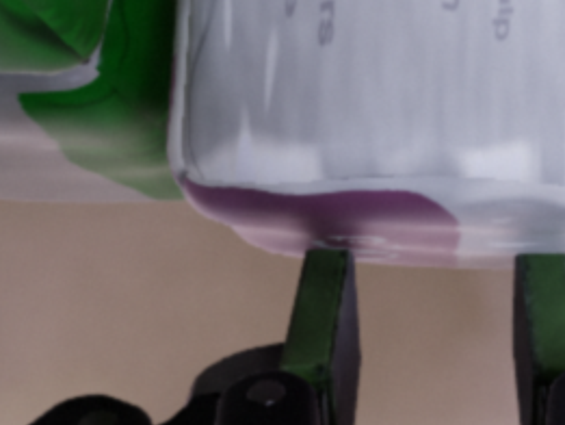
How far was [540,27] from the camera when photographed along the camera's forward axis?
11.7 centimetres

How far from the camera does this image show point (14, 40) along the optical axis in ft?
0.37

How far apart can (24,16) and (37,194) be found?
0.282 ft

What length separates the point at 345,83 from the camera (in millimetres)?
120

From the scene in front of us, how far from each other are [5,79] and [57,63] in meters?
0.01

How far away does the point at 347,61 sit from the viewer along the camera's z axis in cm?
12.0

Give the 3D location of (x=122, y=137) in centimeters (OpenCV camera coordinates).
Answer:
(-2.1, -1.0, 14.7)

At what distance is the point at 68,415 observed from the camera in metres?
0.13

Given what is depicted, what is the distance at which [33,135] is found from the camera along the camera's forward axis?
0.14 m

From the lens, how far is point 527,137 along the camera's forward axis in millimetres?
115

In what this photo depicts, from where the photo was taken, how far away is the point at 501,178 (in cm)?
11.8

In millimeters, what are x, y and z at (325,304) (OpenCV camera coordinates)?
(6, 13, 149)

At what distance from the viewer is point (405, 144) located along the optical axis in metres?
0.12

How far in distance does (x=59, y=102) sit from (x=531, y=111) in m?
0.06

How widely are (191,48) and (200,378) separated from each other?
4.4cm

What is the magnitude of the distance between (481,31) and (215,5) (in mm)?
31

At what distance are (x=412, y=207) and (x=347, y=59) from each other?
0.061ft

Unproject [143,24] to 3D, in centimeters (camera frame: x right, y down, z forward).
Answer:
(-1.7, -2.3, 13.6)
